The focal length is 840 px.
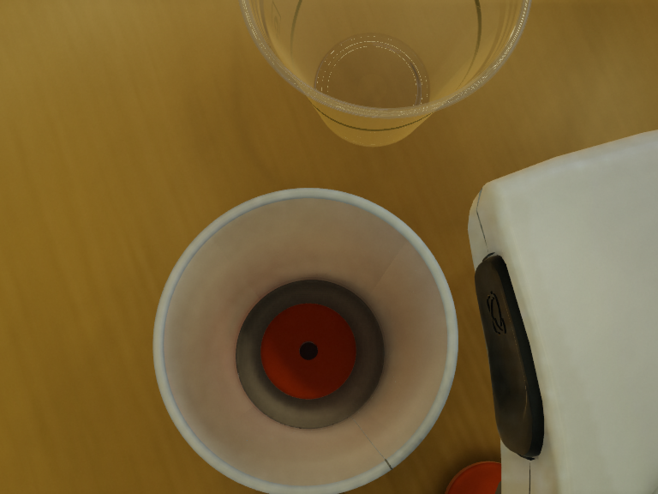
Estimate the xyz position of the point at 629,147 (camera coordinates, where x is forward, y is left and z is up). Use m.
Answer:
(0.127, -0.046, 0.015)

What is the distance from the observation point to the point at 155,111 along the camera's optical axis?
1.202 ft

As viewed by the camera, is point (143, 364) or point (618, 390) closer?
point (618, 390)

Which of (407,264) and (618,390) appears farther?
(407,264)

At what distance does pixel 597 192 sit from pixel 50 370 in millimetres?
278

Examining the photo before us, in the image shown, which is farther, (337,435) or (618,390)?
(337,435)

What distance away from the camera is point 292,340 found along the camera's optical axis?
0.33m

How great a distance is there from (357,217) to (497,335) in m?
0.13

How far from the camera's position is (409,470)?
1.121 feet

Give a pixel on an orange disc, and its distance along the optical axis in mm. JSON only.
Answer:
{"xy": [334, 338], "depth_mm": 333}

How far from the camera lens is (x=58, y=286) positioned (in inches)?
13.89

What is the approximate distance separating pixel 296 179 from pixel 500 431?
241 millimetres

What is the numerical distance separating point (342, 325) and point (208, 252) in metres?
0.09

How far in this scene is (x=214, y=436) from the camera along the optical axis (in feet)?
0.83

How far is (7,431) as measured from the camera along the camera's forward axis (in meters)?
0.34

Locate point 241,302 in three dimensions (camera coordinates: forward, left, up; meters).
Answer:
(0.323, 0.034, -0.021)

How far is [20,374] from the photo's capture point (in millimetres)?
347

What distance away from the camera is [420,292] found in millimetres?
266
